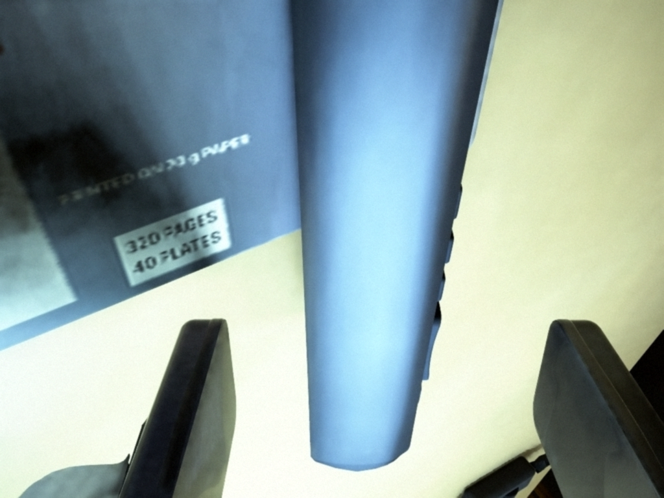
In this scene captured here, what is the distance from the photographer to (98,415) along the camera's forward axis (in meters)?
0.147

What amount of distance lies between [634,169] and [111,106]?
0.674ft

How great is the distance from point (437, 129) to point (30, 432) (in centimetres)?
11.8

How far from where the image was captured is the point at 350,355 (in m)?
0.109

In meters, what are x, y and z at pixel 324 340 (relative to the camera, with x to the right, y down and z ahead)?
(-0.001, 0.016, 0.108)

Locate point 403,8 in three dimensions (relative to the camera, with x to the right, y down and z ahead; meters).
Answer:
(0.008, -0.027, 0.066)

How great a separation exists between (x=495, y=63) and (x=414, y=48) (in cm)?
8.5

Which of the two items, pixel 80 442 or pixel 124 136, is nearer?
pixel 124 136

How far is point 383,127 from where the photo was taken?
7.7 cm

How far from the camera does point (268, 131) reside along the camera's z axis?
83mm

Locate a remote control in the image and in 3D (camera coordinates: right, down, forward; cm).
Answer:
[363,294], at (0.5, 0.7, 9.8)

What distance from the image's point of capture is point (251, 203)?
0.090 m

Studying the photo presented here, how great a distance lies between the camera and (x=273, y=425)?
7.71 inches

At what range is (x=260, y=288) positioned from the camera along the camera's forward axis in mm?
151

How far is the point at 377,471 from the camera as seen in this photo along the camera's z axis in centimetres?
27.0

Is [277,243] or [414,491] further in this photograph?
[414,491]

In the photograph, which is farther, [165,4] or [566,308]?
[566,308]
